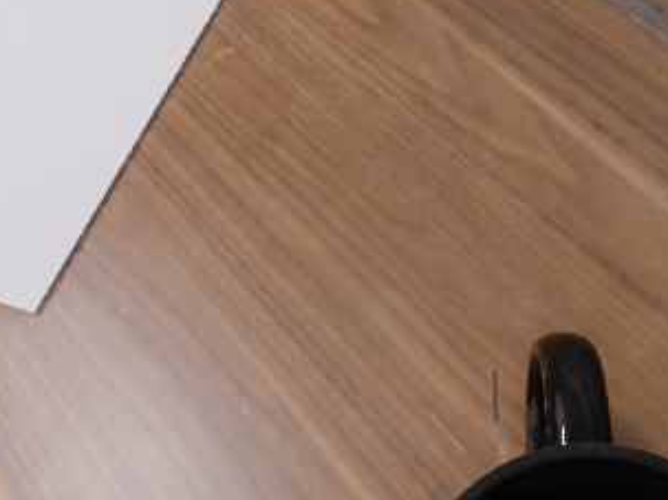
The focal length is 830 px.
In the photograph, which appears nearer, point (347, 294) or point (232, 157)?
point (347, 294)

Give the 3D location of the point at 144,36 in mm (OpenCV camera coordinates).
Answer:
(-94, -107, 426)

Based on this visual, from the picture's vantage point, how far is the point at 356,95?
15.54 inches

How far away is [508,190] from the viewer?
14.12 inches

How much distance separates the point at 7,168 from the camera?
1.293 feet

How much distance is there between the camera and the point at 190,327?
345 mm

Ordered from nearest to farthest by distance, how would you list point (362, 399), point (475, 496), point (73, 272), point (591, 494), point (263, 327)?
1. point (475, 496)
2. point (591, 494)
3. point (362, 399)
4. point (263, 327)
5. point (73, 272)

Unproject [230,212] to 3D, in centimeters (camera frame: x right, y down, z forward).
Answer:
(-4.5, -1.6, 37.1)

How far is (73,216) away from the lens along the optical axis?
14.81 inches

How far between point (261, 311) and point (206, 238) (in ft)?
0.146

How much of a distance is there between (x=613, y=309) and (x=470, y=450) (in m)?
0.082

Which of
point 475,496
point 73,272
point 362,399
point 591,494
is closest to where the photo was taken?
point 475,496

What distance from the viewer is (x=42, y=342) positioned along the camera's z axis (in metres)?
0.350

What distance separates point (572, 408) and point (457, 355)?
11.1 cm

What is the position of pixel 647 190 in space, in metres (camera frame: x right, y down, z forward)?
(0.135, -0.026, 0.350)

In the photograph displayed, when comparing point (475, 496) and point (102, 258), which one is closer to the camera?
point (475, 496)

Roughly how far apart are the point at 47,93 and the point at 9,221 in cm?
7.2

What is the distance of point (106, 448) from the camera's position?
32.4cm

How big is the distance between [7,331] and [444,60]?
0.230 meters

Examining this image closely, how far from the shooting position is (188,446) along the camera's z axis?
320 millimetres

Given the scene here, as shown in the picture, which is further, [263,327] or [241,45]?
[241,45]

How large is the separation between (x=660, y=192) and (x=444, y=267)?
0.100m

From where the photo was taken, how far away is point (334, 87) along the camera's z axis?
399mm
